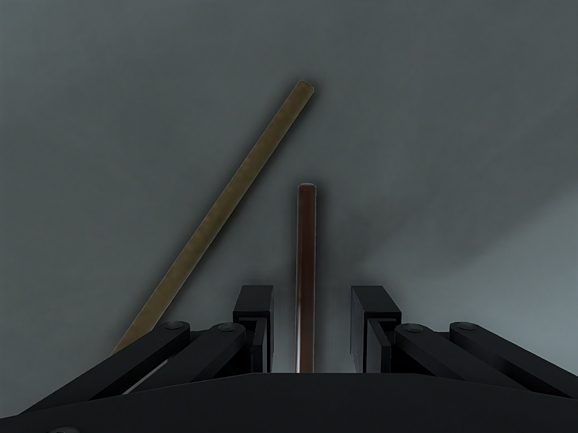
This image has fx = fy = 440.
Check the distance from my fingertips to point (300, 371). A rough figure will do. Write numbers in words.
Two centimetres.
Is point (130, 331) to the gripper's left or to its right?
Left.
What move in the plane at right angles to the fingers makes the tool tip face point (304, 350) head-on? A rough figure will do. Write numbers in words.
Zero centimetres left; one centimetre down.
